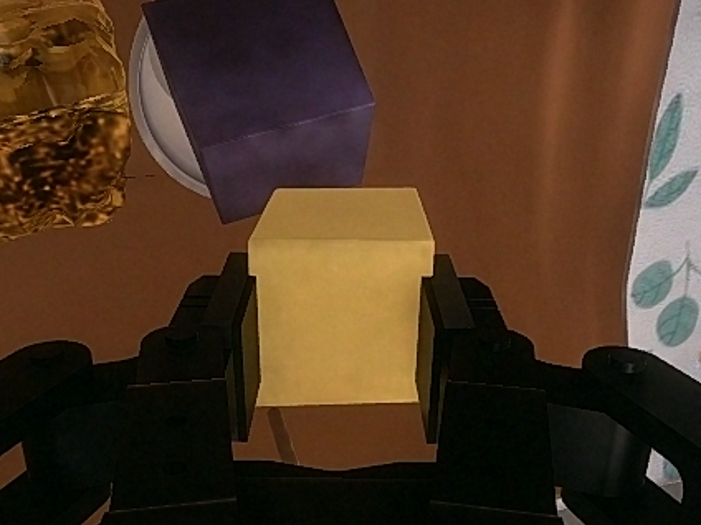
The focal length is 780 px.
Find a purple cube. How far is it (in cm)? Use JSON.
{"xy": [232, 58], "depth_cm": 21.8}
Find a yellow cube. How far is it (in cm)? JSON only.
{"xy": [328, 302], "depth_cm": 14.5}
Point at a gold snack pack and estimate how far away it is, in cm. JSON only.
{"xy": [22, 151], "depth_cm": 16.3}
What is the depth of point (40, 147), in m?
0.164
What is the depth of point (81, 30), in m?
0.163
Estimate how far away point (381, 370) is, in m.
0.152
